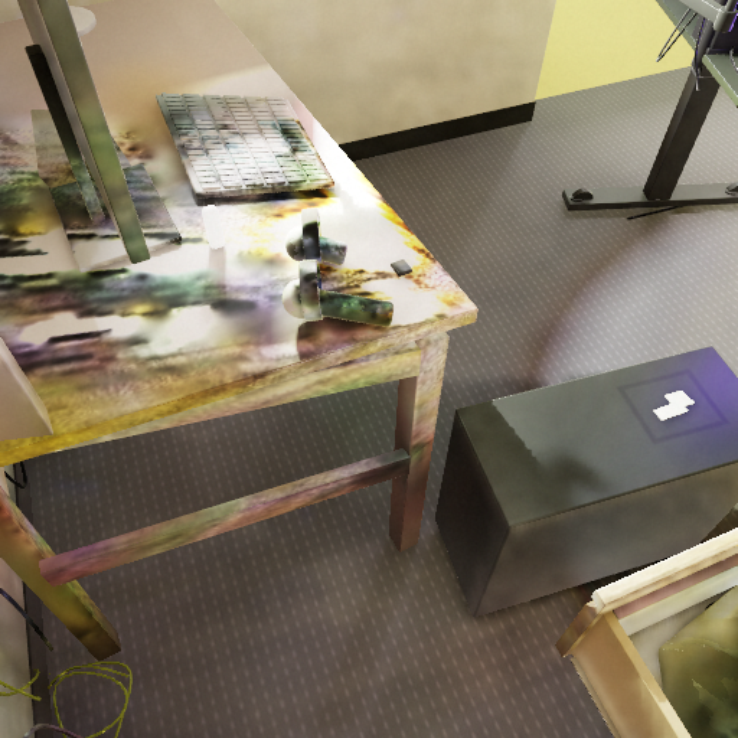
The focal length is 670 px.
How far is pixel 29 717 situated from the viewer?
48.11 inches

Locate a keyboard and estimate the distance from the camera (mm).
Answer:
(208, 144), 1181 mm

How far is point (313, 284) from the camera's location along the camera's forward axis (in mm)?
889

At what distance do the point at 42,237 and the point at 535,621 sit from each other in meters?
1.206

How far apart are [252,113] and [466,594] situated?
1060 mm

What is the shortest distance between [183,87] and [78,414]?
2.577ft

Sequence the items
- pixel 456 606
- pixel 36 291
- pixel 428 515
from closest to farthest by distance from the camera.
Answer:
pixel 36 291
pixel 456 606
pixel 428 515

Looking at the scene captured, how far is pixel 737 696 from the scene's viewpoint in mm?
743

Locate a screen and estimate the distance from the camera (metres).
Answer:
[133, 218], 0.787 metres

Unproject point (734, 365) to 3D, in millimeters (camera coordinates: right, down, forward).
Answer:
(1017, -10, 1872)

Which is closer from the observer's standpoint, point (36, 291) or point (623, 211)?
point (36, 291)

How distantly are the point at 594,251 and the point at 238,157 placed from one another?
4.515 ft

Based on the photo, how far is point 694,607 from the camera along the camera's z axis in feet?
2.927

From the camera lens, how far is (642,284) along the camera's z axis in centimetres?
206.5

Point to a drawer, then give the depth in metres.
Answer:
(600, 643), 0.779 metres

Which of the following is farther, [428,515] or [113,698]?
[428,515]

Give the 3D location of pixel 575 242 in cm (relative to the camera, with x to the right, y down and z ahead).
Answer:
(67.1, -40.9, 218.0)

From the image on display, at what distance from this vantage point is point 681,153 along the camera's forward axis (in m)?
2.120

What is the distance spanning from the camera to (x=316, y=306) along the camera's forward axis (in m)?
0.896

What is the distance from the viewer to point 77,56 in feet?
2.084
